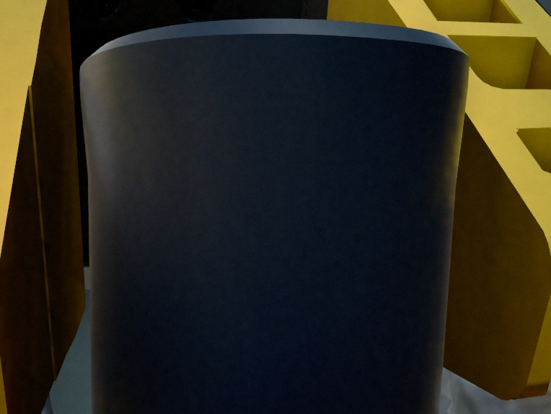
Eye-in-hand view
Operator: How far is the surface at 285,29 from where the picture was taken?
A: 38 mm
B: 23 mm
C: 101 mm
D: 62 mm
Robot: A: 38 mm
Operator: how far is it the surface at 77,315 to the surface at 506,238
A: 92 mm
B: 57 mm
Robot: B: 57 mm
Operator: Camera-to-surface at 135,86 range?
A: 90 mm
B: 43 mm
Robot: B: 43 mm
Operator: Of the surface at 506,238 and the surface at 77,315, which sits deeper in the scene?
A: the surface at 77,315
B: the surface at 506,238
Robot: A: the surface at 77,315
Operator: Is the surface at 347,179 at less than 20 mm from the camera?
A: No
B: Yes
Robot: A: No
